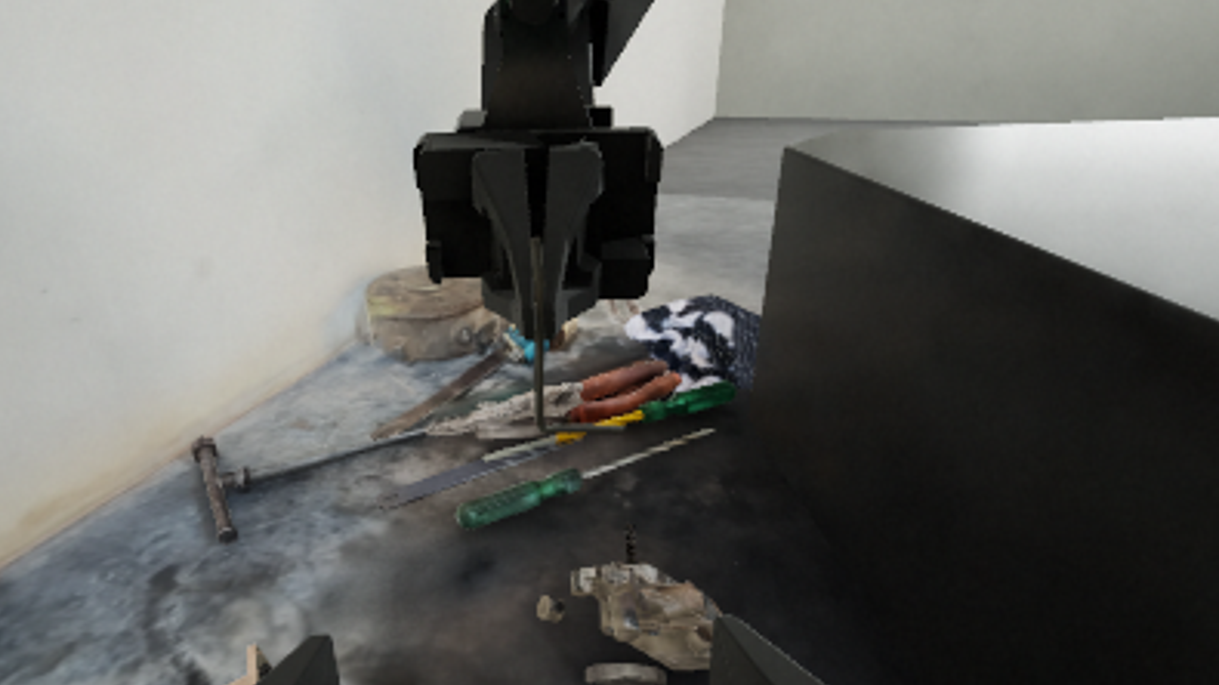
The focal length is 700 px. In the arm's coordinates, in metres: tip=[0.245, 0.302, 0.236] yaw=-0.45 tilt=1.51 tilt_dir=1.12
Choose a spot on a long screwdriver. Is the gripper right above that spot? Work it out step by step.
Long screwdriver: at (492, 501)
Where the gripper would land: below the picture
Error right in the picture ≈ -0.022 m
Error up in the picture ≈ 0.336 m
Picture right, in the arm's axes = (cos(yaw), sin(yaw)) = (cos(-0.45), sin(-0.45)) = (0.900, -0.435)
Picture up, in the arm's axes = (-sin(yaw), cos(yaw)) = (0.435, 0.900)
Move = error right × picture right + error up × picture up = -0.022 × (0.900, -0.435) + 0.336 × (0.435, 0.900) = (0.126, 0.312) m
New position = tip + move = (0.245, 0.302) + (0.126, 0.312) = (0.371, 0.614) m
Length of the move = √(0.126² + 0.312²) = 0.336 m
Lined up (within 0.02 m)? 0.336 ≥ 0.02, so no
